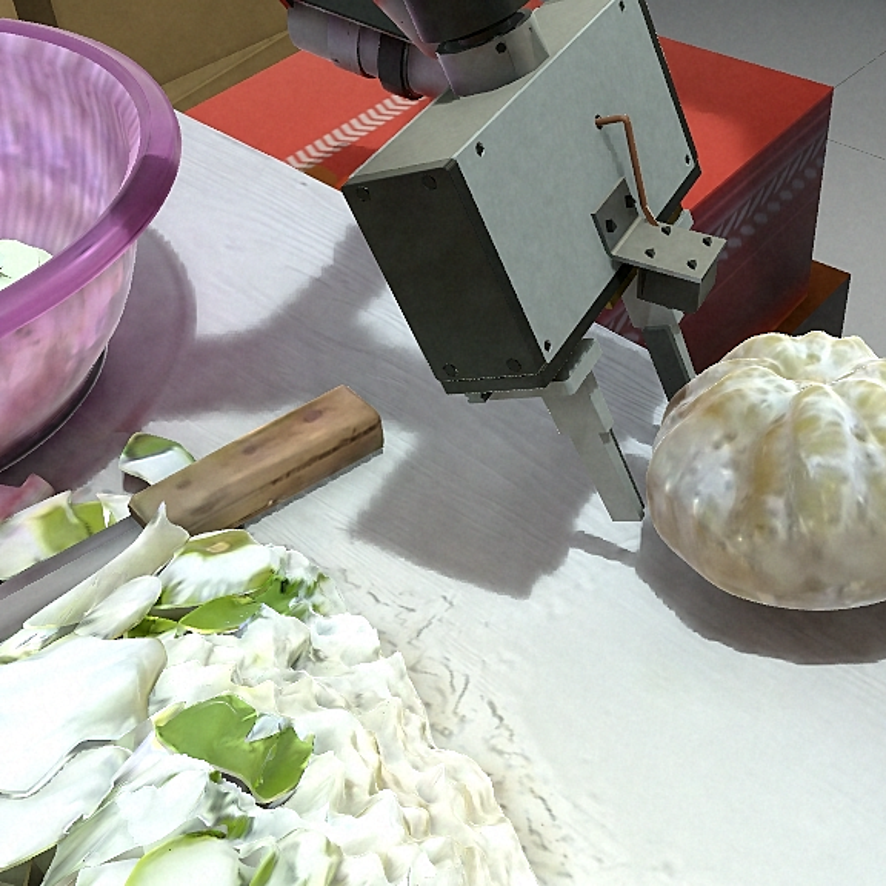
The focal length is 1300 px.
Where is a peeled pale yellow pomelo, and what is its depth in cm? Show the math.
Location: (763, 445)
Opposite edges: (745, 598), (875, 355)
Apparent size = sqrt((875 - 745)**2 + (598 - 355)**2) = 276 px
Actual size ~ 10.4 cm
Distance from the camera = focal length * actual size / apparent size = 1300 * 10.4 / 276 = 49.0 cm
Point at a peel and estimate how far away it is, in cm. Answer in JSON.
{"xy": [214, 560], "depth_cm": 49.3}
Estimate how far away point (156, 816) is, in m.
0.389
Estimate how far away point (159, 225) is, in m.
0.729
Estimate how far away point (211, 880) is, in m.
0.379
